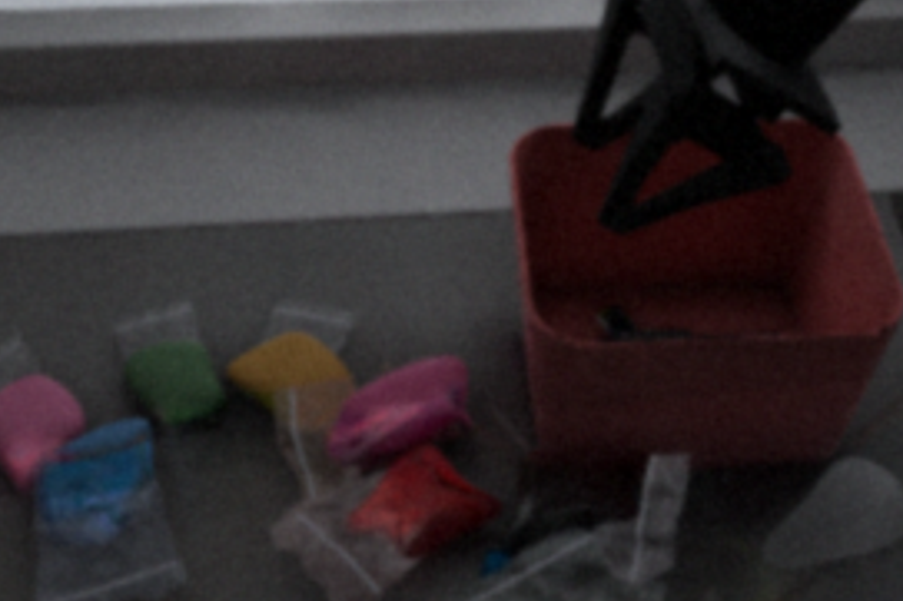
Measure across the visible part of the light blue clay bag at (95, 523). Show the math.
True size ≈ 5.5 cm
Edge pixels: (37, 538), (162, 508)
Size in the image = √((162 − 37)² + (538 − 508)²) = 129 px
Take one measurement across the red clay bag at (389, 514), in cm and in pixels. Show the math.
True size ≈ 8.1 cm
Edge pixels: (307, 574), (454, 468)
Size in the image = √((454 − 307)² + (574 − 468)²) = 181 px
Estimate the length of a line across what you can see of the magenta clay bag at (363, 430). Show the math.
True size ≈ 8.8 cm
Edge pixels: (279, 447), (464, 410)
Size in the image = √((464 − 279)² + (447 − 410)²) = 189 px
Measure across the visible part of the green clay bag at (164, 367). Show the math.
True size ≈ 4.1 cm
Edge pixels: (126, 381), (207, 352)
Size in the image = √((207 − 126)² + (381 − 352)²) = 86 px
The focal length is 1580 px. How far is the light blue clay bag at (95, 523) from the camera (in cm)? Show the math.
Distance = focal length × true size ÷ size in the image = 1580 × 5.5 ÷ 129 = 67.4 cm
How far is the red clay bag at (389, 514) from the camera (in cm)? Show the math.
Distance = focal length × true size ÷ size in the image = 1580 × 8.1 ÷ 181 = 70.7 cm
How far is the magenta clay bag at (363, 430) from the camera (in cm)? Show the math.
Distance = focal length × true size ÷ size in the image = 1580 × 8.8 ÷ 189 = 73.6 cm
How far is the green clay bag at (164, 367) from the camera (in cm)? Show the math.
Distance = focal length × true size ÷ size in the image = 1580 × 4.1 ÷ 86 = 75.3 cm
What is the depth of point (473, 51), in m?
0.965
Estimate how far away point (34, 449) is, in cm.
72.7
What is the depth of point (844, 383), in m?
0.709
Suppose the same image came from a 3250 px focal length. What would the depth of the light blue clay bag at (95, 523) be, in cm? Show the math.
Distance = focal length × true size ÷ size in the image = 3250 × 5.5 ÷ 129 = 138.6 cm
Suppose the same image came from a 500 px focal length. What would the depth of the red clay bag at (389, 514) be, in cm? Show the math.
Distance = focal length × true size ÷ size in the image = 500 × 8.1 ÷ 181 = 22.4 cm
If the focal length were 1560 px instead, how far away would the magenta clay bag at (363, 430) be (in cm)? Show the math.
Distance = focal length × true size ÷ size in the image = 1560 × 8.8 ÷ 189 = 72.6 cm
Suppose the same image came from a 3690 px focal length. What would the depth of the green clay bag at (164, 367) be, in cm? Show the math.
Distance = focal length × true size ÷ size in the image = 3690 × 4.1 ÷ 86 = 175.9 cm
